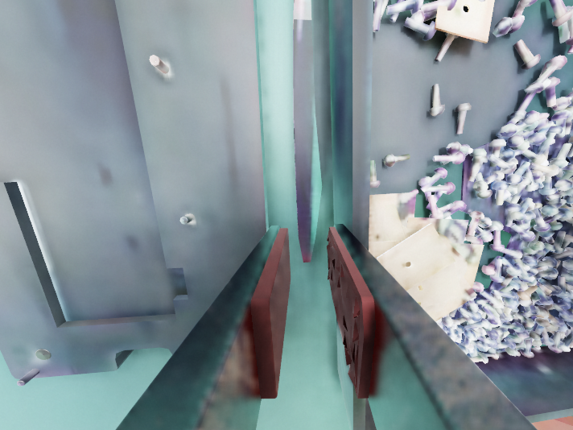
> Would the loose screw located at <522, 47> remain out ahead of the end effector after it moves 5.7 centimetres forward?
no
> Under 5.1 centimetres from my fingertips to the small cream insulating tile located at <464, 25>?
no
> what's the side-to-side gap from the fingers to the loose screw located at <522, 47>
right: 9.2 centimetres
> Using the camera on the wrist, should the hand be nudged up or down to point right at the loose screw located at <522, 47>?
up
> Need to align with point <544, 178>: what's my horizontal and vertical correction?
right: 12.0 centimetres, up: 2.7 centimetres
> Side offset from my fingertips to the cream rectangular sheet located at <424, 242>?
right: 5.3 centimetres
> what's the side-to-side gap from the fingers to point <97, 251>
left: 9.1 centimetres
